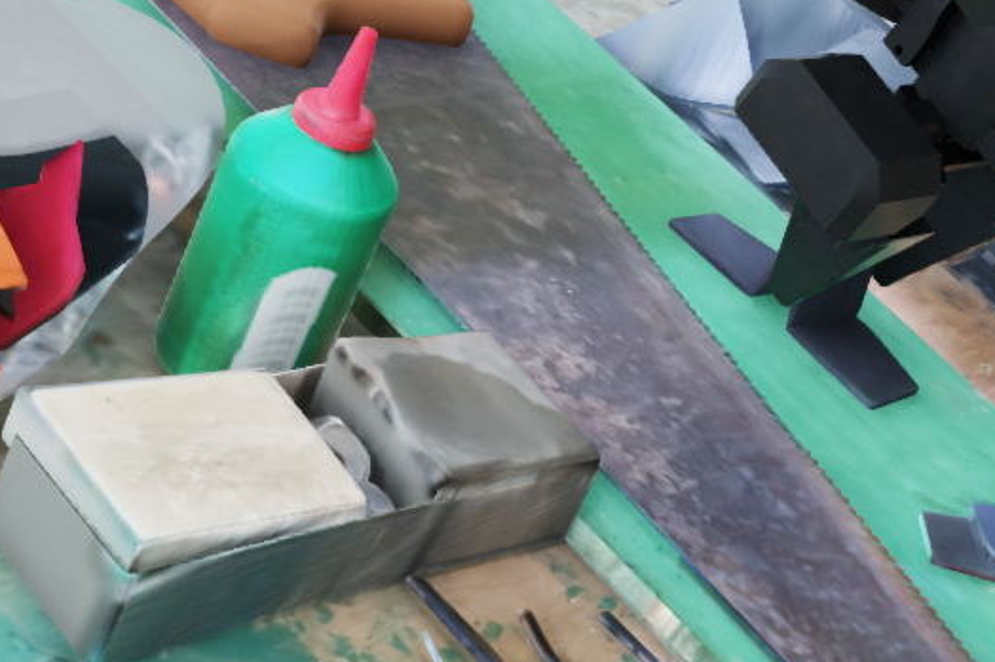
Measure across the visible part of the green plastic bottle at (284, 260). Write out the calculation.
Physical size: about 5.2 cm
Endpoints: (195, 225), (358, 290)
Size in the image = sqrt((358 - 195)^2 + (290 - 225)^2) = 175 px
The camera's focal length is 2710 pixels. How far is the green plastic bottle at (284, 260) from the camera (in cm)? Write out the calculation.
Distance from the camera = focal length * physical size / size in the image = 2710 * 5.2 / 175 = 80.5 cm
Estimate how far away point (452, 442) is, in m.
0.75
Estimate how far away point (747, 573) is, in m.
0.81
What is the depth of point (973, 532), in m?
0.89
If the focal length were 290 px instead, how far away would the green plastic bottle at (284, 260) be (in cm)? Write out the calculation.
Distance from the camera = focal length * physical size / size in the image = 290 * 5.2 / 175 = 8.6 cm
